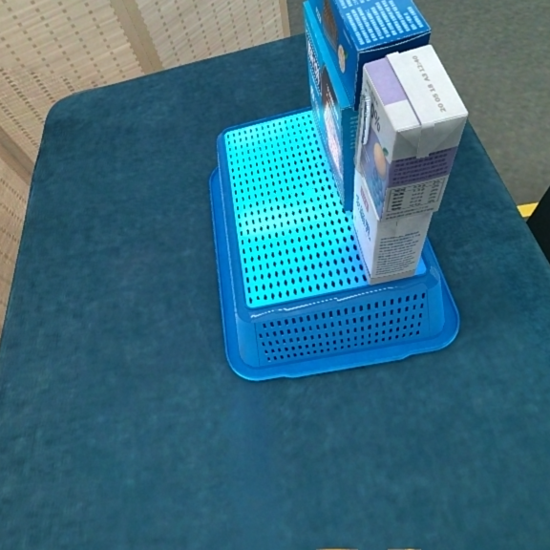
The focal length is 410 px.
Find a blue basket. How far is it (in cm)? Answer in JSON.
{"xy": [433, 285], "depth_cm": 38.3}
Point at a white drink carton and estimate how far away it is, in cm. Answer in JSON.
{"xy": [386, 251], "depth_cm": 33.3}
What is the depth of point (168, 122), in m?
0.73
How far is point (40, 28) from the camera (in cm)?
101.5
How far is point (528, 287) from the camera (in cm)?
45.5
